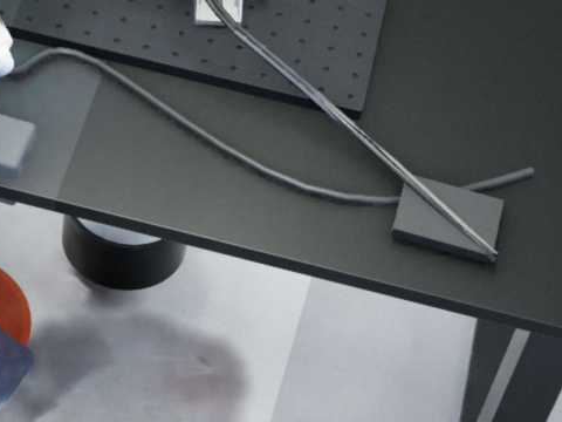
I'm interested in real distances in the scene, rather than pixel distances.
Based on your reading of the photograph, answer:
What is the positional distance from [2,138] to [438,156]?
0.36m

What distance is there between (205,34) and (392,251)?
0.857 feet

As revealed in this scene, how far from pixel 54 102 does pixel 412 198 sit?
306mm

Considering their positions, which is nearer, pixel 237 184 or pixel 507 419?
pixel 237 184

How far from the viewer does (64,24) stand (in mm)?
1526

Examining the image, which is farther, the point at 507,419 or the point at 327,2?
the point at 507,419

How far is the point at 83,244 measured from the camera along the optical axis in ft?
7.30

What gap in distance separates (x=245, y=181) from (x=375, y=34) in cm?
20.4

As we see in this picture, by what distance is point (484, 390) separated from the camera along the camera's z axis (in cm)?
221.9

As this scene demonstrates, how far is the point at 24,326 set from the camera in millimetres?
2179

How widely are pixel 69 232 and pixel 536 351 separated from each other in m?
0.65

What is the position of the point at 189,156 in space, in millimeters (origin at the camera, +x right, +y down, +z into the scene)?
(-75, -45, 1470)

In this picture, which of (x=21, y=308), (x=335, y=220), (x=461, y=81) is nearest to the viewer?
(x=335, y=220)

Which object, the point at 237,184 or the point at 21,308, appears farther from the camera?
the point at 21,308

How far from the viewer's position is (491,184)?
1.49 metres

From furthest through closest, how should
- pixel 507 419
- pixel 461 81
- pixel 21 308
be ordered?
pixel 21 308, pixel 507 419, pixel 461 81

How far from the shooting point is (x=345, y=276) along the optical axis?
1.42 meters

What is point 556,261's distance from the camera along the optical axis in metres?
1.46

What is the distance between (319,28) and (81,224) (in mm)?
722

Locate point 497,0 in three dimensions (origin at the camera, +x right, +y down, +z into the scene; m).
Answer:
(0.197, -0.192, 1.641)

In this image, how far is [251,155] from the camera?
4.857 feet

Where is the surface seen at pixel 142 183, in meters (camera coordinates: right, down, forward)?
(-0.112, -0.022, 1.445)

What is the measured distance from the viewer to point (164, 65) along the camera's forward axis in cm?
151.5
